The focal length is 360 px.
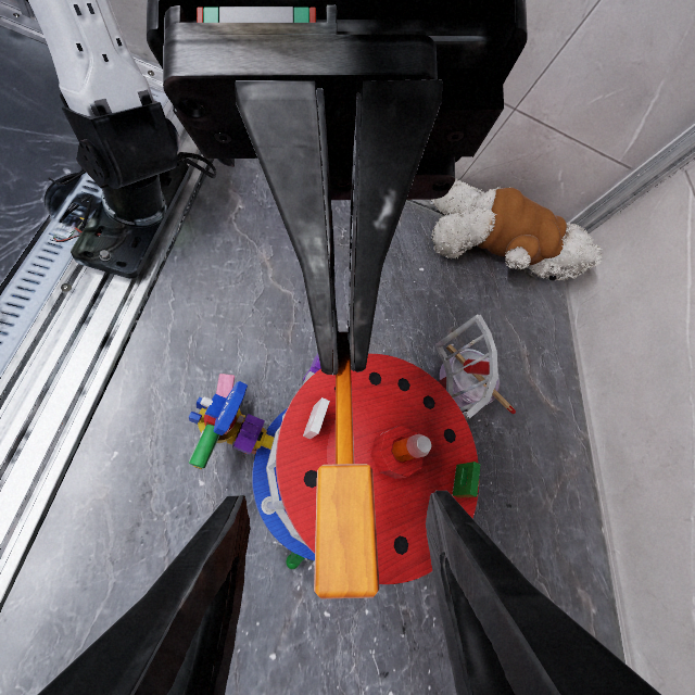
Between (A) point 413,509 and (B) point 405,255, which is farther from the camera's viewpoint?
(B) point 405,255

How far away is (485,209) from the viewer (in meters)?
0.644

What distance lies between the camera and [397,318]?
1.863ft

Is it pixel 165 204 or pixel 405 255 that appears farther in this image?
pixel 405 255

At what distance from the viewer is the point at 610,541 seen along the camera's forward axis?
56.2cm

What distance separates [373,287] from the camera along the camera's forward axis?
0.105 meters

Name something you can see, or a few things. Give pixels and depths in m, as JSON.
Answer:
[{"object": "green cylinder", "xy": [202, 456], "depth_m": 0.293}, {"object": "wooden cylinder", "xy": [406, 450], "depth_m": 0.230}, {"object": "purple block", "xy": [250, 426], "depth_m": 0.329}, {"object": "orange wooden block", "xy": [352, 577], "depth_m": 0.077}]

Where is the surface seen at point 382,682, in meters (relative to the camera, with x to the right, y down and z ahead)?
(0.037, 0.349, 0.376)

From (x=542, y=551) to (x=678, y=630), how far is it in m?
0.180

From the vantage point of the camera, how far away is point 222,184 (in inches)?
21.89

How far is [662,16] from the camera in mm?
478

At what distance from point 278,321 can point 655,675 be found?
0.680m

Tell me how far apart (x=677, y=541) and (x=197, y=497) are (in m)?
0.624

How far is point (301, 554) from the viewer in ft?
1.132

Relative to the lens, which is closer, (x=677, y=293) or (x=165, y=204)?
(x=165, y=204)

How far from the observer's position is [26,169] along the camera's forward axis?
0.455 metres

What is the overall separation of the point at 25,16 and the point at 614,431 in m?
1.129

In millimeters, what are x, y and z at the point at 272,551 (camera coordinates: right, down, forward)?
(-81, 219, 388)
